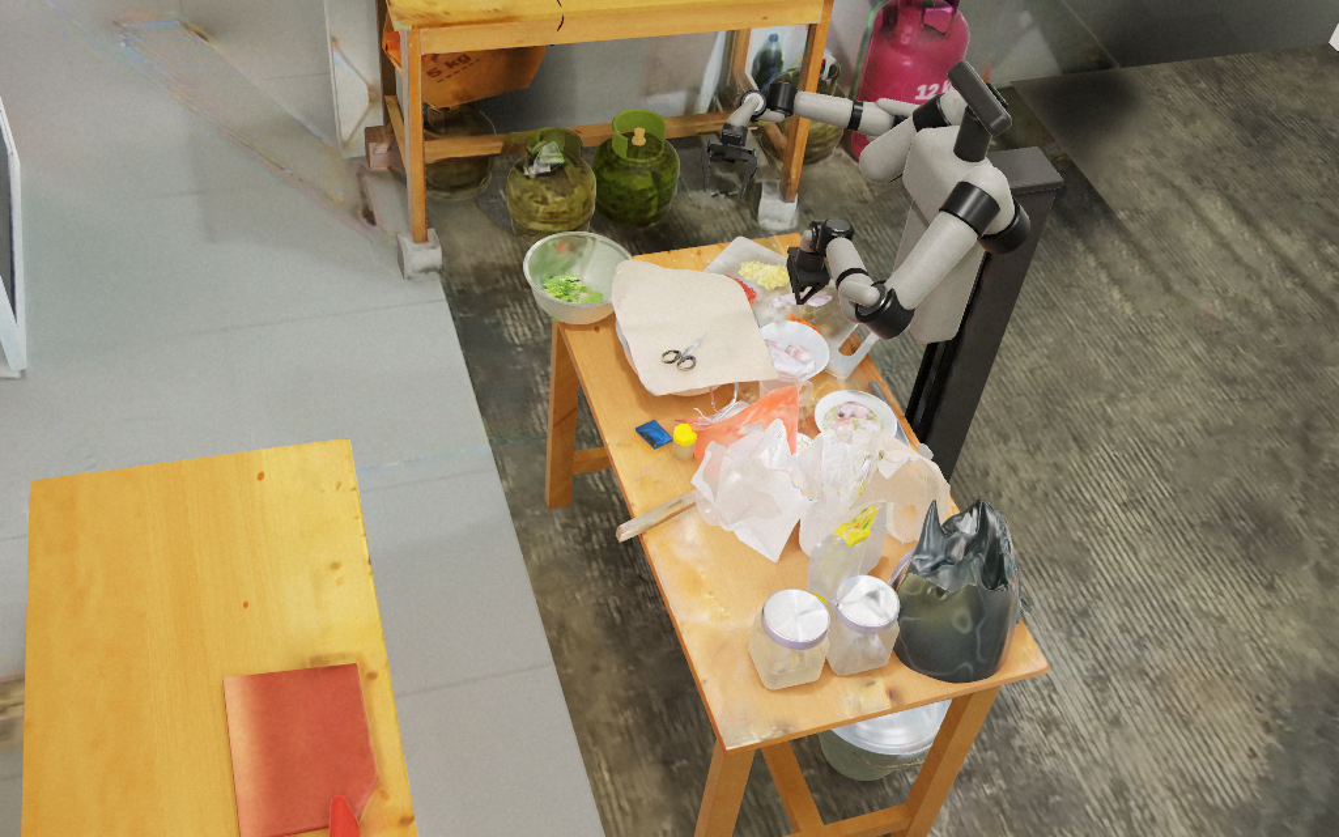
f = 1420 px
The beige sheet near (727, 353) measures 0.27 m across.
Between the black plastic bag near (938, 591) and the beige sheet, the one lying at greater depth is the beige sheet.
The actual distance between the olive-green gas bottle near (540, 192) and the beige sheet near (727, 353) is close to 1.50 m.
